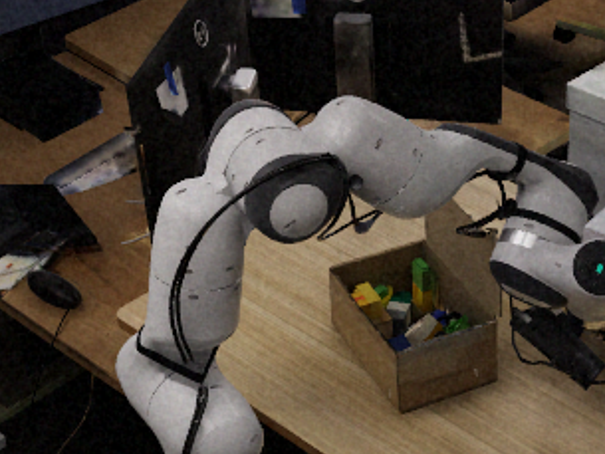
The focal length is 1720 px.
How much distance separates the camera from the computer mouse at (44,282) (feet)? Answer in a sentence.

I'd estimate 10.0 ft.

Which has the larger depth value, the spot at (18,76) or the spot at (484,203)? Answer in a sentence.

The more distant is the spot at (18,76).

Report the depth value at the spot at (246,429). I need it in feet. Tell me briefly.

Estimated at 6.7 ft.

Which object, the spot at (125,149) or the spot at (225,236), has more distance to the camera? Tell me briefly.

Looks like the spot at (125,149).

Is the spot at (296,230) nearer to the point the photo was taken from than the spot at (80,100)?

yes

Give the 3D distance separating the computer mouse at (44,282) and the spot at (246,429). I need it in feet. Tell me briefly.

3.6 ft or so.

